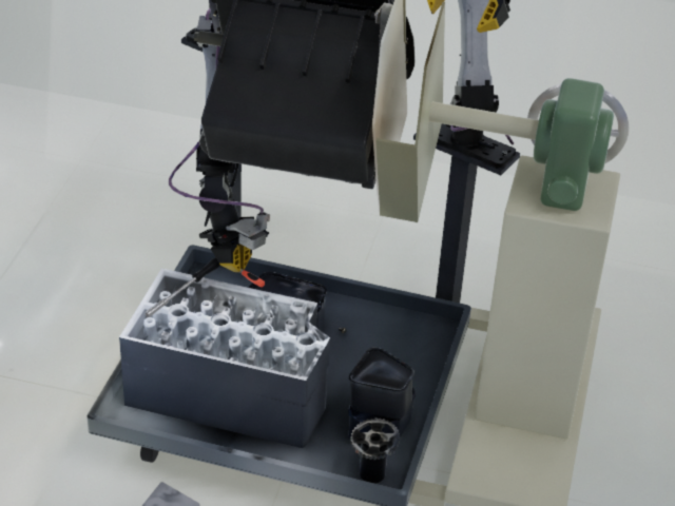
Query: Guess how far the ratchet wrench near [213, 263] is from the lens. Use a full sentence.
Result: The ratchet wrench near [213, 263] lies at roughly 3.01 metres from the camera.
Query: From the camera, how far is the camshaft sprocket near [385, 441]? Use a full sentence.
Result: Seen from the camera, the camshaft sprocket near [385, 441] lies at a depth of 2.84 metres.
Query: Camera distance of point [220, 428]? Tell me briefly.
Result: The image puts point [220, 428] at a depth of 2.99 metres.
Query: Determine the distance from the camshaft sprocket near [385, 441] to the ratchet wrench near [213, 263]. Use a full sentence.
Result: A string stretched from the camshaft sprocket near [385, 441] to the ratchet wrench near [213, 263] would measure 0.51 metres.
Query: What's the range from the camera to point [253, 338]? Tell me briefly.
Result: The distance between the lens and point [253, 338] is 2.95 metres.
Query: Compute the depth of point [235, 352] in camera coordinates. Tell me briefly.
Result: The distance between the lens and point [235, 352] is 2.93 metres.
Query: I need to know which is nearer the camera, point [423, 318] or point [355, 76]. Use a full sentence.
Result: Point [423, 318] and point [355, 76] differ in depth, and the closer of them is point [355, 76].
